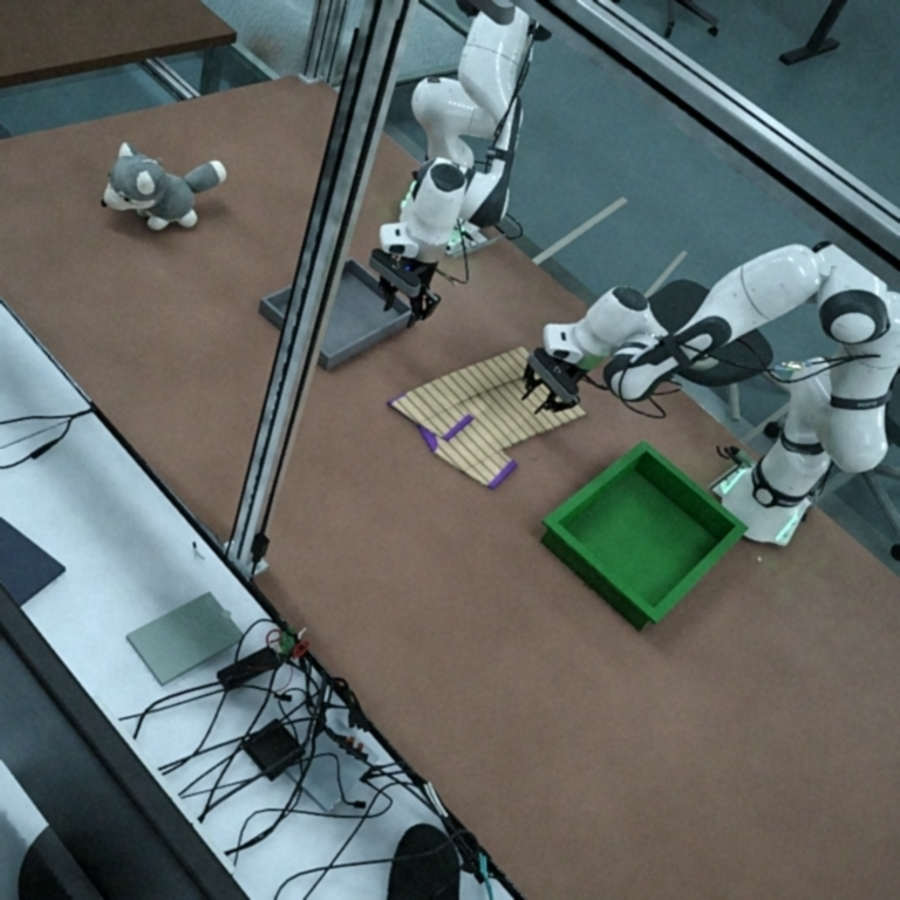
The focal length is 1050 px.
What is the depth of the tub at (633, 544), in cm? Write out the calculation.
Actual size ≈ 28.6 cm
Edge pixels: (590, 482), (694, 583)
Size in pixels = sqrt((694 - 590)^2 + (583 - 482)^2) = 145 px
Depth = focal length * actual size / size in pixels = 1050 * 28.6 / 145 = 207.1 cm
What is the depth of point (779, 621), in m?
2.125
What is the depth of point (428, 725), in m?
1.741
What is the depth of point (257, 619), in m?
1.784
